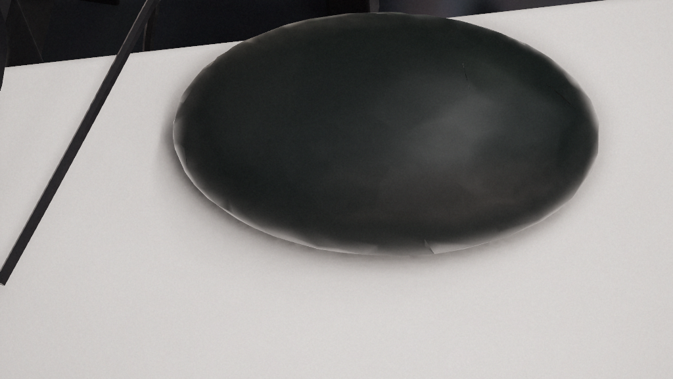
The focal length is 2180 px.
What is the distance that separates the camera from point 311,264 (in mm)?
509

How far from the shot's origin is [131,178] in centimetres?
51.9

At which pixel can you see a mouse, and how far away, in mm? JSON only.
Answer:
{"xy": [394, 131], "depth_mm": 484}

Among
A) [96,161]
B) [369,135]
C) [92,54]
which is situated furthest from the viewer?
[92,54]

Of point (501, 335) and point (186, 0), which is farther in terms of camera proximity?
point (186, 0)

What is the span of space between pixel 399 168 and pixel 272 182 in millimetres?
29

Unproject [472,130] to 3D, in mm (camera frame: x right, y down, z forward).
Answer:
(30, -13, 485)

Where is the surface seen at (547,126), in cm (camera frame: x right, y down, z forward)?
(4.8, -1.4, 49.1)

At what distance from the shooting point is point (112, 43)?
1.263 meters

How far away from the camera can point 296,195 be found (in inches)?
19.30

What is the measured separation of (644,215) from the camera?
50.9 cm

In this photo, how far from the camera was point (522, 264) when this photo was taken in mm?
506

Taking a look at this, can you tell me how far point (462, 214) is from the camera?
0.490m

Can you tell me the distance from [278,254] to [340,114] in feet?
0.140

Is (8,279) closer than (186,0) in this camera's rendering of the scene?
Yes

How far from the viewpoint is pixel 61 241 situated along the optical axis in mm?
514

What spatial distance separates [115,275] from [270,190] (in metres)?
0.046

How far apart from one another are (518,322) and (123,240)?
0.094m
